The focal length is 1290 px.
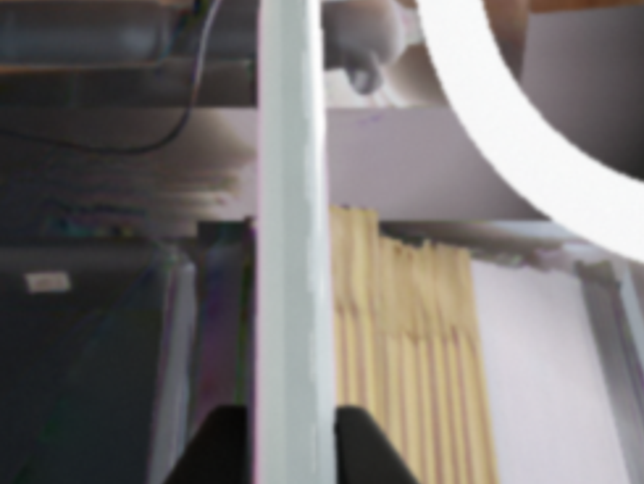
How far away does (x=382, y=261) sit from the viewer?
0.53 m

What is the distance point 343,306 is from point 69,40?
157mm

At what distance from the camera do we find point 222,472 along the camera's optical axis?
0.10 metres

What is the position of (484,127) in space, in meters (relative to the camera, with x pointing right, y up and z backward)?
(0.062, 0.043, -0.493)

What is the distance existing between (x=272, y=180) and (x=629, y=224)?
0.35 meters

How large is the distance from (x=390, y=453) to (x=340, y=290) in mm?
410

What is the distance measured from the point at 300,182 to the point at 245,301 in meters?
0.40

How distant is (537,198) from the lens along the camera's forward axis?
484 mm

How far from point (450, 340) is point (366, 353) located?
0.110 ft

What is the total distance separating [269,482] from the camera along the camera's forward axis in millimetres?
103

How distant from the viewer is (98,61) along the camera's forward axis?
53.4 cm

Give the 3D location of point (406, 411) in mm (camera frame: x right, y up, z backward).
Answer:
(30, -61, -463)

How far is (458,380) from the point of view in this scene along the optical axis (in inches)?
18.72

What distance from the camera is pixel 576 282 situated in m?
0.53

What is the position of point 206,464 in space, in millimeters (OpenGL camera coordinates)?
(-9, -17, -100)

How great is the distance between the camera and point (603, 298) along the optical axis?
0.52m

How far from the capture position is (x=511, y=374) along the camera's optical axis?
479 millimetres
